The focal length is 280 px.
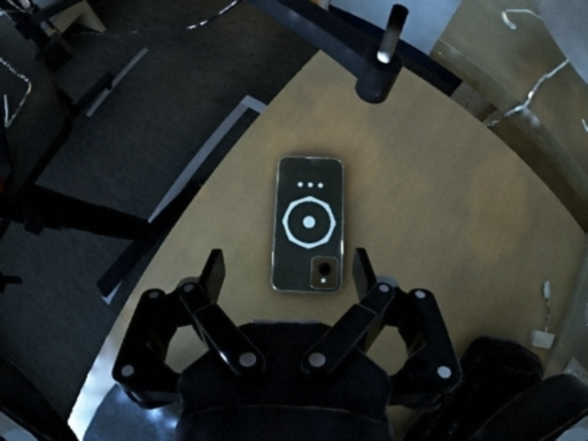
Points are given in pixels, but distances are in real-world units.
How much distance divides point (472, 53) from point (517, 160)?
20.3cm

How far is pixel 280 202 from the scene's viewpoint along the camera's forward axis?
29.6cm

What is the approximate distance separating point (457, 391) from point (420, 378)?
227 millimetres

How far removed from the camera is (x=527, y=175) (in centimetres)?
31.1

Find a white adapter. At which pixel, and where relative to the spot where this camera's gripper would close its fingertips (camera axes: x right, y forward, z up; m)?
(538, 341), offset (0.356, 0.070, -0.154)

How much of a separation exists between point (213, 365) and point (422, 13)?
4.535 ft

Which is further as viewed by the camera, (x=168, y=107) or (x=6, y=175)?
(x=168, y=107)

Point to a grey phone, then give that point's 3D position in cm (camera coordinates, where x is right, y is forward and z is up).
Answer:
(302,209), at (0.9, 29.4, 1.2)

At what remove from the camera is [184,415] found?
2.89 inches

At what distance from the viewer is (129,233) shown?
846 mm

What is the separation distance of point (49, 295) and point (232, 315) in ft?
4.603

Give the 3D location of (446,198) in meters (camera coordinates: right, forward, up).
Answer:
(0.188, 0.306, 0.028)

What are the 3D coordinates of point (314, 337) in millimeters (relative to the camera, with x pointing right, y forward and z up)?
(9, 110, -49)

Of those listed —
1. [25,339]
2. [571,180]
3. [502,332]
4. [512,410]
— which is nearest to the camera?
[512,410]

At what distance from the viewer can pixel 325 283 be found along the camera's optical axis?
0.280 meters

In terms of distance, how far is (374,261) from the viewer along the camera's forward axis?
29.5 cm

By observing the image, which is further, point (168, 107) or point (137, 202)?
point (168, 107)

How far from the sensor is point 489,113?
436mm

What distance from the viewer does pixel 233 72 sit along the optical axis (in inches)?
45.39
